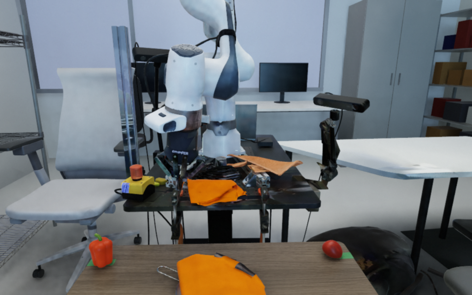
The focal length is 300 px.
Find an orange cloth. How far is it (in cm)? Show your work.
Pixel: (197, 195)
Opposite edges: (188, 192), (245, 193)
Span in pixels = √((245 − 188)² + (193 − 192)²) = 57 px
Actual span ≈ 17.4 cm
Distance from the camera = focal length × actual span / span in pixels = 300 × 17.4 / 57 = 91.6 cm
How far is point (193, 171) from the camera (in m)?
0.745
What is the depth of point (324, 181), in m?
1.067
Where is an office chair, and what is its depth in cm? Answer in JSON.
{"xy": [80, 162], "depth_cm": 176.7}
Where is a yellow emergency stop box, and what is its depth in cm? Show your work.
Pixel: (144, 185)
Opposite edges: (138, 164), (138, 200)
Span in pixels = 200 − 164 = 36 px
Actual span ≈ 11.0 cm
Distance from the camera = focal length × actual span / span in pixels = 300 × 11.0 / 36 = 91.7 cm
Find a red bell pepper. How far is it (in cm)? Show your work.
Pixel: (105, 250)
Opposite edges: (100, 236), (100, 267)
Span in pixels = 267 − 236 = 31 px
Actual span ≈ 7.1 cm
Distance from the camera = focal length × actual span / span in pixels = 300 × 7.1 / 31 = 68.7 cm
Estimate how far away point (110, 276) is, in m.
0.646
